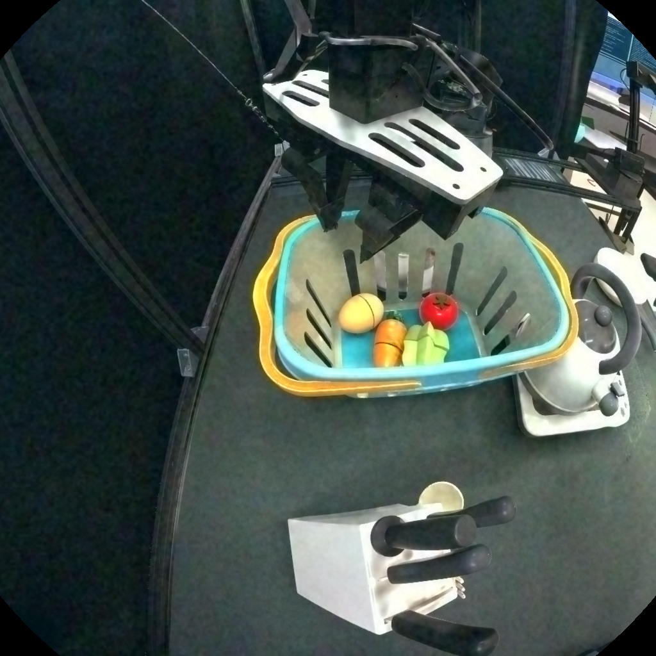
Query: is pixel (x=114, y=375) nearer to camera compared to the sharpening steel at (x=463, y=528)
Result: No.
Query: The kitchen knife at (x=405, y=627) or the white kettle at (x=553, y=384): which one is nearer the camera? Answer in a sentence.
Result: That's the kitchen knife.
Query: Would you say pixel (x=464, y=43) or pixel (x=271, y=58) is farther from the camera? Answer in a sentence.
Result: Pixel (x=271, y=58) is the farther one.
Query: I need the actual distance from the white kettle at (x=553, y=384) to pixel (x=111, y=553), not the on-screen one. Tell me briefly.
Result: Estimated: 44.6 cm.
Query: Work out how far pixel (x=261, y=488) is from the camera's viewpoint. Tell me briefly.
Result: 26.3 cm.
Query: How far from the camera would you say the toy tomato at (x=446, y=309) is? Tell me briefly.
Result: 30.4 cm from the camera.
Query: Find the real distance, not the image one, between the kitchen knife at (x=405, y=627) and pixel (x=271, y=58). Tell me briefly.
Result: About 86.7 cm, straight-line.
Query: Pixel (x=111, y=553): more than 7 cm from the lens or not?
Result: Yes.
